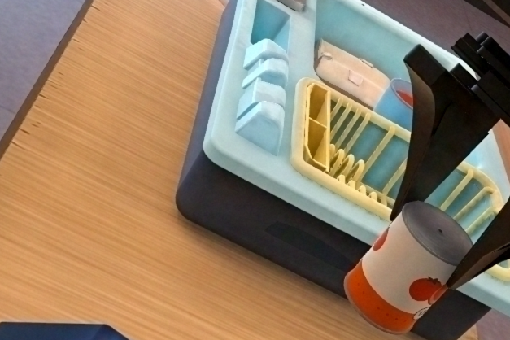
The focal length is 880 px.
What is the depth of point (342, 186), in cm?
56.9
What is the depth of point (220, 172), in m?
0.575
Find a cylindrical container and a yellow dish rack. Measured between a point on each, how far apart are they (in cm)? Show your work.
Cylindrical container: pixel (395, 270), depth ≈ 45.7 cm
Yellow dish rack: pixel (309, 97), depth ≈ 64.5 cm
Gap in the image plane ≈ 10.7 cm
Depth gap = 64.5 - 45.7 = 18.8 cm
Straight-line distance = sqrt(gap in the image plane^2 + depth gap^2) = sqrt(10.7^2 + 18.8^2) = 21.6 cm
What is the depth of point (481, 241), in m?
0.422
